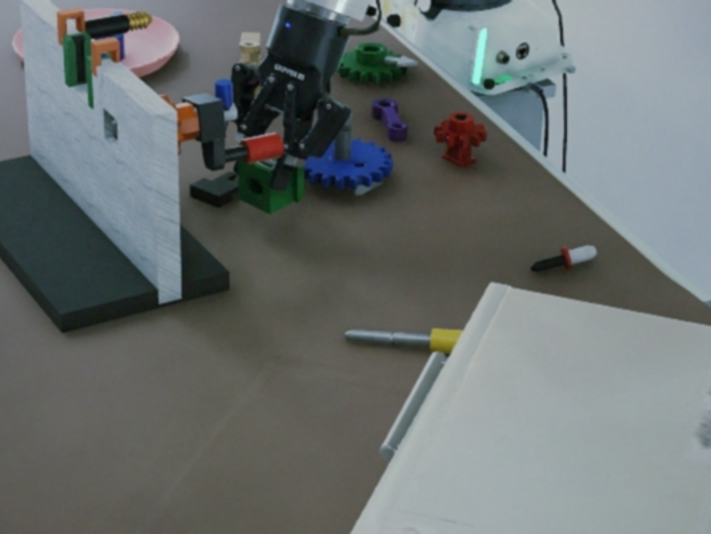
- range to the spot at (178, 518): 4.7 ft.
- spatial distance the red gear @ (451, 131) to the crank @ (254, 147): 1.1 ft.
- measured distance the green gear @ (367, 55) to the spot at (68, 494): 2.9 ft.
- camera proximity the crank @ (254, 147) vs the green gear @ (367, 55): The crank.
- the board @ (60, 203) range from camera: 6.0 ft.
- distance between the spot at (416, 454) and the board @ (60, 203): 2.6 ft.
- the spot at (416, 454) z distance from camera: 3.8 ft.
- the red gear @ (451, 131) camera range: 6.4 ft.
